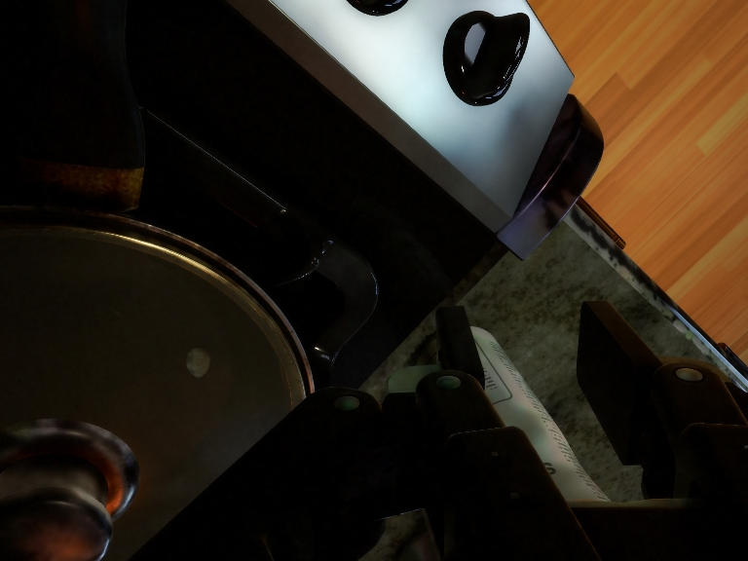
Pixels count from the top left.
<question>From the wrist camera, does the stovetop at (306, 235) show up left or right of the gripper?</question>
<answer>left</answer>
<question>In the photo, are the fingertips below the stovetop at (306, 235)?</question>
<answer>yes</answer>
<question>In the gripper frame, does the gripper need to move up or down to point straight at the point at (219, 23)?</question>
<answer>up</answer>
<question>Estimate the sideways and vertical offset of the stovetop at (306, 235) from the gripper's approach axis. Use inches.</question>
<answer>2.6 inches to the left, 0.7 inches down</answer>
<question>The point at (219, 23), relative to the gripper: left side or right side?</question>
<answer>left</answer>
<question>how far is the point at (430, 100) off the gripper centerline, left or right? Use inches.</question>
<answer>0.4 inches to the left</answer>
